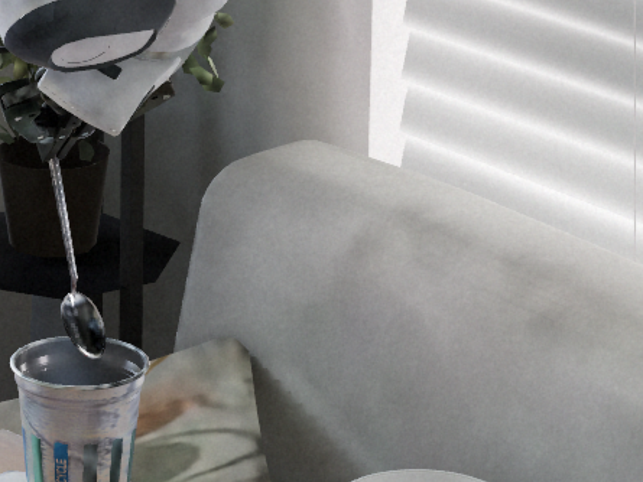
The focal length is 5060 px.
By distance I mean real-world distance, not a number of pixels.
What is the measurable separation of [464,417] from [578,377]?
146 mm

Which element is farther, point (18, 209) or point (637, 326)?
point (18, 209)

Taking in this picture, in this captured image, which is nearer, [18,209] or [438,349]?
[438,349]

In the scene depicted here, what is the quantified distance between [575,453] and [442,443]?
16.5 cm

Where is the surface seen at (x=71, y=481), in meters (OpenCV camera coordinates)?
(-0.174, 0.168, 3.520)

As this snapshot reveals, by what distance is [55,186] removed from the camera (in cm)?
351.7

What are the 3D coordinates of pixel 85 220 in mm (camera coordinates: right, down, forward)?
(-232, -21, 4972)

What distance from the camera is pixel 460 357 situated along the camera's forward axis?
4596 mm

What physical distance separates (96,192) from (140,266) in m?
0.10

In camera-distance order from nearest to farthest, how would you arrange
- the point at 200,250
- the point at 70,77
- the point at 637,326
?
the point at 70,77 → the point at 637,326 → the point at 200,250

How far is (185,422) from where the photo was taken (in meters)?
4.66

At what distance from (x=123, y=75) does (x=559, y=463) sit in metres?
1.27

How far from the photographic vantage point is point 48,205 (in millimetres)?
4948

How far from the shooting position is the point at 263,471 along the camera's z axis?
461.1 centimetres

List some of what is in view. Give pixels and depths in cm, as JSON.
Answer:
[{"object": "metal spoon", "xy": [81, 308], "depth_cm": 352.3}, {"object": "silver tumbler", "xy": [97, 403], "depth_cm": 349.5}]

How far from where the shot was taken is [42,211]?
4952mm

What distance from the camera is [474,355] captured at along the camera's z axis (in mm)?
4583

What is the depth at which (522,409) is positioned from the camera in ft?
14.90
